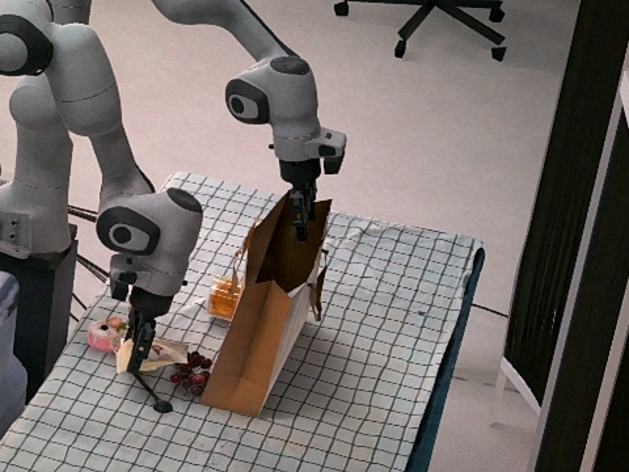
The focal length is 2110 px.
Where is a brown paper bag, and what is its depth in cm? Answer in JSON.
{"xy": [287, 261], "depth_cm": 406.7}
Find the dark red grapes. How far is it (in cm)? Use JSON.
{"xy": [178, 376], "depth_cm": 384.7}
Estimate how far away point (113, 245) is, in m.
3.635
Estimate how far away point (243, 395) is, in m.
3.800
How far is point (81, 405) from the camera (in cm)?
375.8
